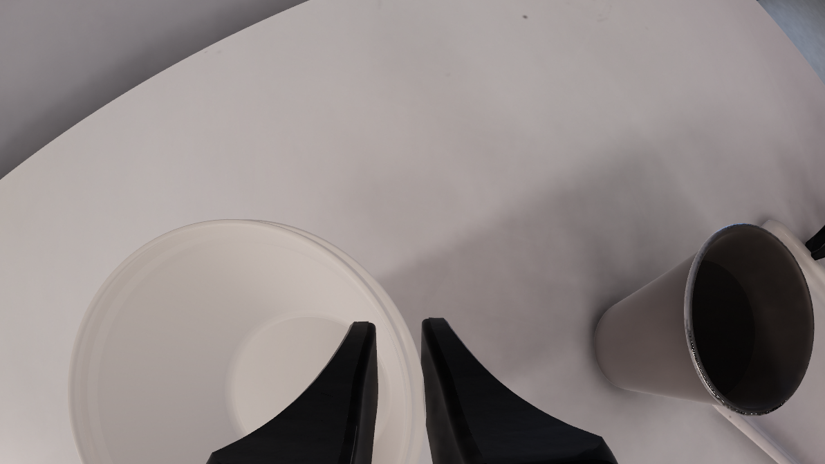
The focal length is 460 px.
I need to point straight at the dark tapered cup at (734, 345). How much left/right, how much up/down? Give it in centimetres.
That's 18.0 cm right and 5.1 cm down.

